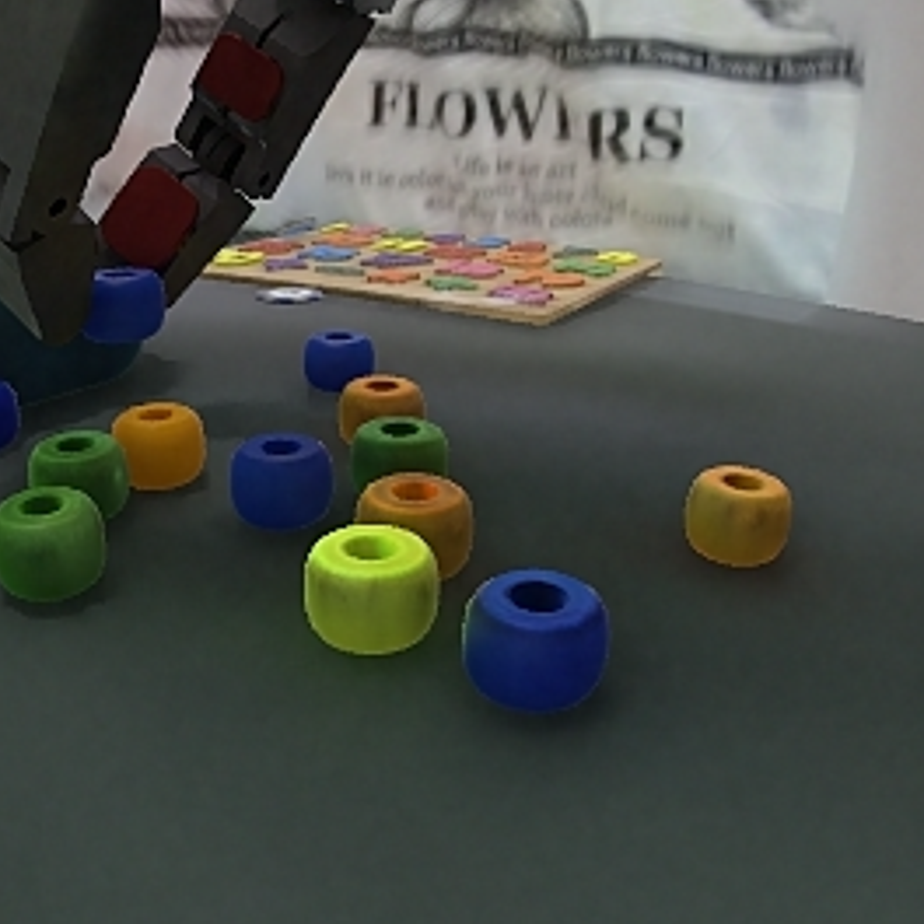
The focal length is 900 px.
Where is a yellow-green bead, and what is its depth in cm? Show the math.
Pixel: (386, 593)
Opposite edges: (304, 589), (436, 589)
Span in the image = 436 - 304 = 132 px
Physical span ≈ 2.7 cm
Distance from the camera = focal length × physical span / span in the image = 900 × 2.7 / 132 = 18.4 cm
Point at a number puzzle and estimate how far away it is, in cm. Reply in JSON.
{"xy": [540, 295], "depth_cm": 49.6}
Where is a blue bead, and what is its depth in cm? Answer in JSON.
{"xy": [141, 299], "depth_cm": 24.7}
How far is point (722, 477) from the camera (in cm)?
23.4
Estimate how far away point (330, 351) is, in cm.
33.4
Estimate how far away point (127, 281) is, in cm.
24.5
